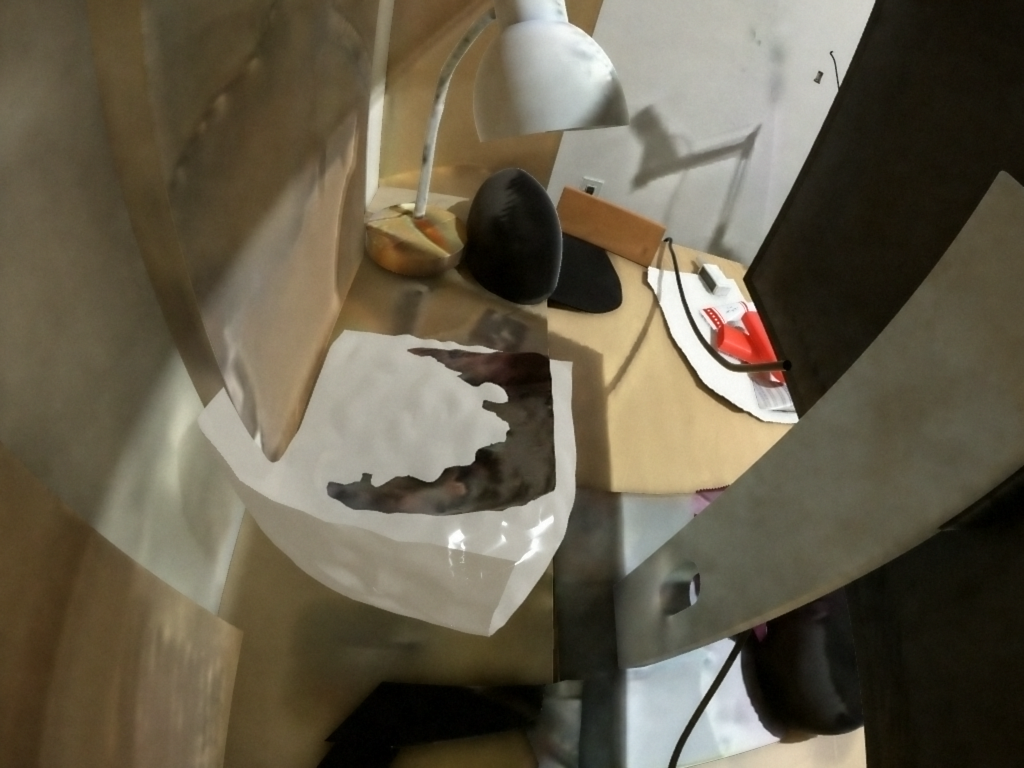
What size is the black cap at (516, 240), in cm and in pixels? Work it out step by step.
True size ≈ 19.2 cm
Opposite edges: (474, 197), (584, 311)
Apparent size = √((584 - 474)² + (311 - 197)²) = 158 px
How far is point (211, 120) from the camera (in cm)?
15.5
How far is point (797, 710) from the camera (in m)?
0.277
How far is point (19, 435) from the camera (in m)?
0.100
